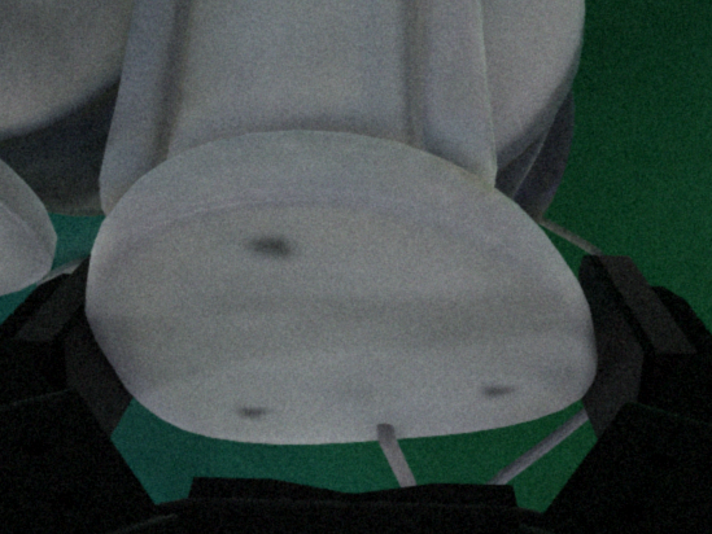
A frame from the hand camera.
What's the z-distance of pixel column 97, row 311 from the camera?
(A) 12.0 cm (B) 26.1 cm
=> A
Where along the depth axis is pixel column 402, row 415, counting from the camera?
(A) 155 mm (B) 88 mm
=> A
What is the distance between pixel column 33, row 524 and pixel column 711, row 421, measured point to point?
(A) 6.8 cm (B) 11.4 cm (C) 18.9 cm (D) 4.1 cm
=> A
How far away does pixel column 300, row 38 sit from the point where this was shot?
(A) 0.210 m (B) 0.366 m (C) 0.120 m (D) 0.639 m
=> C
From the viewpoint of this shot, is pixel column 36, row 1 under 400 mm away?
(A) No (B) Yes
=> B
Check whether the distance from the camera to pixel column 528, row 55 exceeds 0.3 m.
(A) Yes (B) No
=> B
